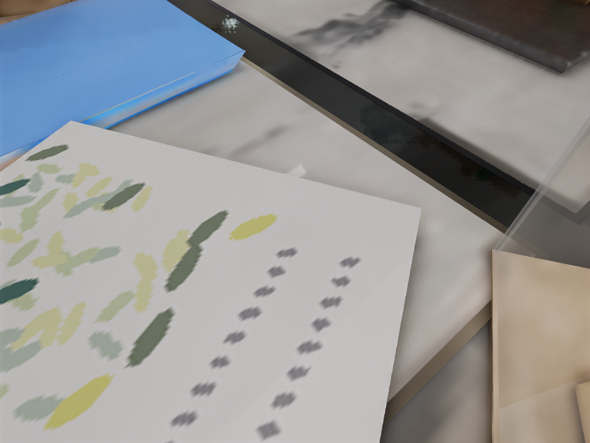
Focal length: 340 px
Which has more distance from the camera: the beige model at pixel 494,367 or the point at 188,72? The farther one is the point at 188,72.
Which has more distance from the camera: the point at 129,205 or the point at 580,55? The farther one is the point at 580,55.
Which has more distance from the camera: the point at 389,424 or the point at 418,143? The farther one is the point at 418,143.
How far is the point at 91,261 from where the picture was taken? Its depth is about 7.2 inches.
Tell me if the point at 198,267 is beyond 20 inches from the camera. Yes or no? no
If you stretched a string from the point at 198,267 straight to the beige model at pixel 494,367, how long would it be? About 5.7 inches apart.
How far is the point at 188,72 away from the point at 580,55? That's roughly 12.7 inches.
